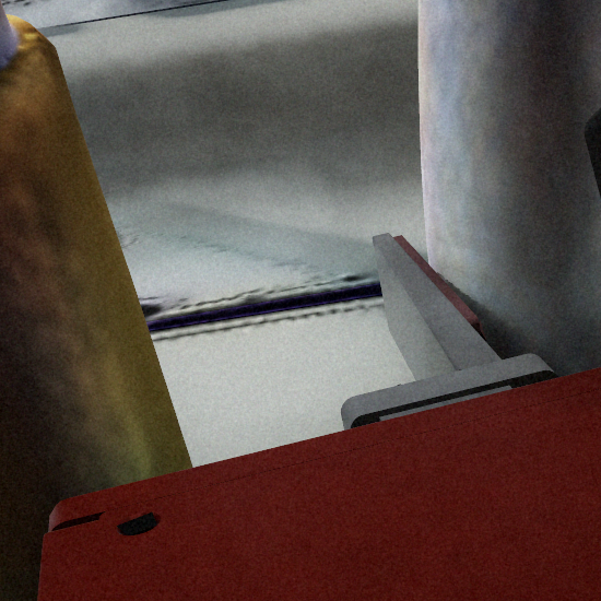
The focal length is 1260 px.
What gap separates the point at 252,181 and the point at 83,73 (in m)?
0.094

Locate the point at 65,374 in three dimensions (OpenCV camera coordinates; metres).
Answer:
(-0.036, 0.011, 0.191)

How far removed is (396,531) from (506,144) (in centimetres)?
9.5

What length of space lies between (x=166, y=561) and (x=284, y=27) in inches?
12.22

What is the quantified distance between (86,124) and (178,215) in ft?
0.207

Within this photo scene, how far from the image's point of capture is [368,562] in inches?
4.38

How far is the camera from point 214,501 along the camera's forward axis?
12.8 centimetres

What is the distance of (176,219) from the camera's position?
325mm

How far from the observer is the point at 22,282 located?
18.1cm

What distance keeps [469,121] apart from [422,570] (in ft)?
0.337

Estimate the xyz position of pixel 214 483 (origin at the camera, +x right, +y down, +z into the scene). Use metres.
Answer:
(-0.009, 0.019, 0.132)

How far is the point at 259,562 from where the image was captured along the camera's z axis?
0.115 m

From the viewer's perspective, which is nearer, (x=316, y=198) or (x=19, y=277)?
(x=19, y=277)

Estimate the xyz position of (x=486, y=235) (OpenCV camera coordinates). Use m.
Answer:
(0.030, -0.011, 0.205)

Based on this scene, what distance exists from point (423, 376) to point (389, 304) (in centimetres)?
3.0

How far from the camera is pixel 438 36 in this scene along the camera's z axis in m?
0.193

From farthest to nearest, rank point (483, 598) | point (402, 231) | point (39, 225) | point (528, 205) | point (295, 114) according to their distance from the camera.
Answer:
point (295, 114), point (402, 231), point (528, 205), point (39, 225), point (483, 598)

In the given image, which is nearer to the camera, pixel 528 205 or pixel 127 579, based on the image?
pixel 127 579

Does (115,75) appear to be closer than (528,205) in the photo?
No

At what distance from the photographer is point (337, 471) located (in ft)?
0.424

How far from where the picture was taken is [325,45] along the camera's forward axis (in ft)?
1.293

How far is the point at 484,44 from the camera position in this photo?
7.37 inches

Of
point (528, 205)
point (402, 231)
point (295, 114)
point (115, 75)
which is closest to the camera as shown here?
point (528, 205)
